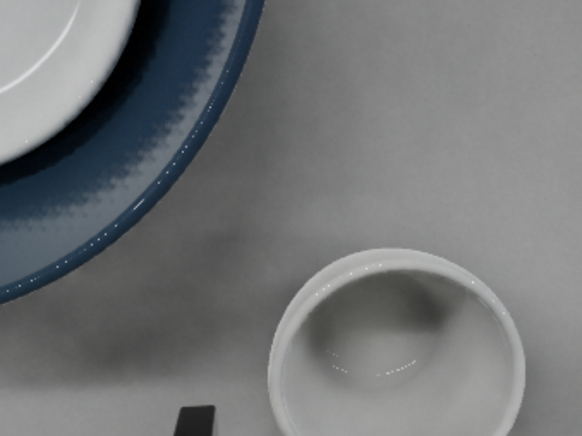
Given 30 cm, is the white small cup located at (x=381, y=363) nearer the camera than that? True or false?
true
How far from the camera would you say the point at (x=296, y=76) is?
The point at (x=296, y=76) sits about 22.2 cm away.
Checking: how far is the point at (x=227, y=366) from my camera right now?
The point at (x=227, y=366) sits about 23.6 cm away.
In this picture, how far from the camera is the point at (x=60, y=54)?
20.2 cm or so.
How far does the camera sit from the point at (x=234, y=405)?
Roughly 23.9 cm.
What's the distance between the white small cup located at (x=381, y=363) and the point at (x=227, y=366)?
4.7 cm or so.
